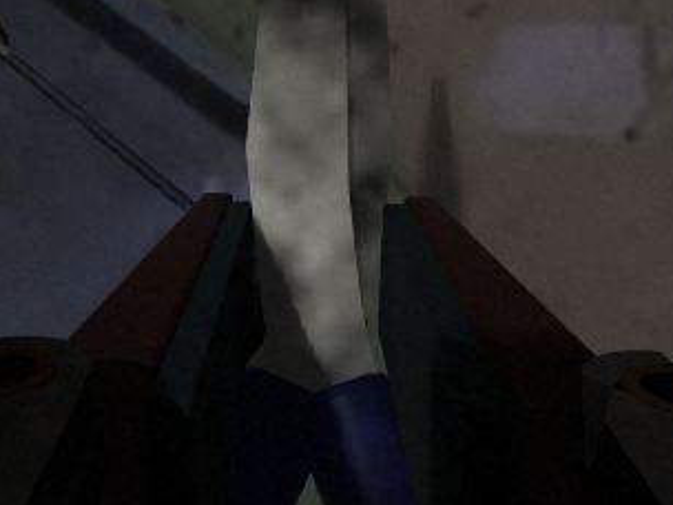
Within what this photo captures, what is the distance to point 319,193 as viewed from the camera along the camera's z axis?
0.105 m

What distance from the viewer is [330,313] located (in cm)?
10.2

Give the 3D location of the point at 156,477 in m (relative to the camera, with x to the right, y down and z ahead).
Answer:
(-0.013, 0.015, 0.052)

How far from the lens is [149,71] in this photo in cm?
32.3

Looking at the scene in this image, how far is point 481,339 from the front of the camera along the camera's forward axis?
62mm

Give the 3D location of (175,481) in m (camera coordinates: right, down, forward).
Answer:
(-0.011, 0.016, 0.053)

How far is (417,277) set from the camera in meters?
0.077

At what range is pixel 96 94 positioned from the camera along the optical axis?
0.326m

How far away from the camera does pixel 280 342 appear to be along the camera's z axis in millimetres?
101

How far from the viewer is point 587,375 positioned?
4.4 cm

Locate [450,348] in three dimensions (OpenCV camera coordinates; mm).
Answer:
(9, 7, 61)

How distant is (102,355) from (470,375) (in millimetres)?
27

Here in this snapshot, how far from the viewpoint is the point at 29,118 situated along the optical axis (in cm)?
33.0
